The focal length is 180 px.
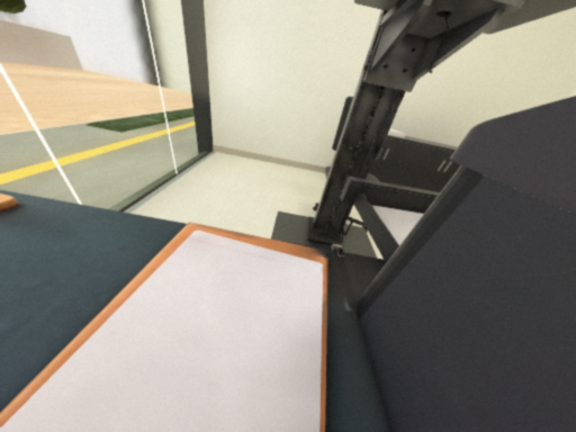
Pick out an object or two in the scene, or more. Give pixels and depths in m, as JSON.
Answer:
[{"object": "orange brown folder", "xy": [141, 277], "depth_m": 0.213}]

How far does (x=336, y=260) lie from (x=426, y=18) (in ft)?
1.700

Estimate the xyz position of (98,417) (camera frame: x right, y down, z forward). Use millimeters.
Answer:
(-135, 144, 126)

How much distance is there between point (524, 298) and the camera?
0.090 metres

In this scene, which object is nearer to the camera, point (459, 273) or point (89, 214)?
point (459, 273)

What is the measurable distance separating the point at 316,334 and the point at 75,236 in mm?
365

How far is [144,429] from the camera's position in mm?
126

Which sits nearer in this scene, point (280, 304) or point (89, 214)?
point (280, 304)

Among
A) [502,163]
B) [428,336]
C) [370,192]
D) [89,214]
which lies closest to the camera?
[502,163]

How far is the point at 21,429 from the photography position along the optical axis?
0.385 ft

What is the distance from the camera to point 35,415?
4.82 inches

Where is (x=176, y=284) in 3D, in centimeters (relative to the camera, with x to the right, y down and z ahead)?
(-13.5, 8.2, 21.3)

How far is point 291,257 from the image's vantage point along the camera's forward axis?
280mm

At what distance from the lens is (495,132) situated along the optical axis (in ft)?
0.374

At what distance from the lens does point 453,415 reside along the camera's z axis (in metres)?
0.113

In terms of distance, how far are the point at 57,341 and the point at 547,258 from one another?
0.365 m

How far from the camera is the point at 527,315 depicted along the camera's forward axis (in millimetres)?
89

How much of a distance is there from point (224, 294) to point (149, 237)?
172 millimetres
